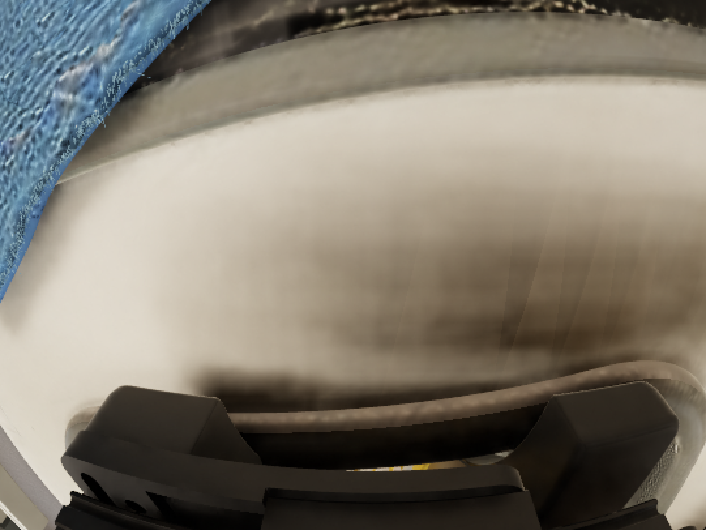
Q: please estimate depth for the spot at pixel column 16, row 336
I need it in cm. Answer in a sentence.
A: From where the picture was taken, the spot at pixel column 16, row 336 is about 7.1 centimetres away.
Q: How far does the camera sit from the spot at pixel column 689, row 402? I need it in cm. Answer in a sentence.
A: The depth of the spot at pixel column 689, row 402 is 5.3 centimetres.
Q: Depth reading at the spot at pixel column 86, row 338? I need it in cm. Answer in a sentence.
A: The spot at pixel column 86, row 338 appears at a camera distance of 6.6 centimetres.
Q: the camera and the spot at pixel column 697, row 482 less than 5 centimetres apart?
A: No
